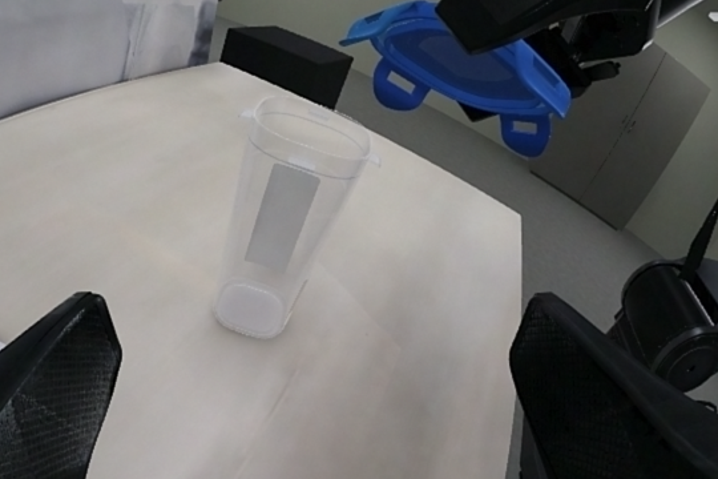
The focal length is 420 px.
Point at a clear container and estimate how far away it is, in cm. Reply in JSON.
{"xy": [289, 189], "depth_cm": 23.3}
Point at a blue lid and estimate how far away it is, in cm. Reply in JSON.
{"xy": [511, 71], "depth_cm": 14.6}
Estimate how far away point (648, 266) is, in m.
0.256
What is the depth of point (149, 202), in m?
0.407
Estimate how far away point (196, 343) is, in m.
0.302
